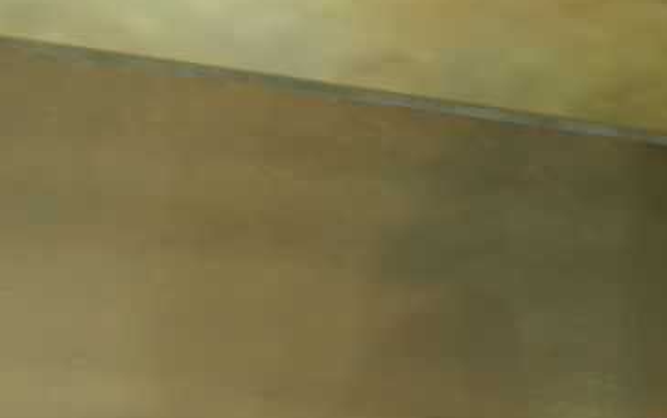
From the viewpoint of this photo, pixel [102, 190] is 0.241 m away.
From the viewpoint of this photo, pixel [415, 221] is 0.250 m away.
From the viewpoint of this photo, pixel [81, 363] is 0.242 m away.
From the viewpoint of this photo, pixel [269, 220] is 0.246 m away.
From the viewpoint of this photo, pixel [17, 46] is 0.123 m away.
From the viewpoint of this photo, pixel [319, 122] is 0.246 m away.
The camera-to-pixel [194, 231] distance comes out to 0.244 m.
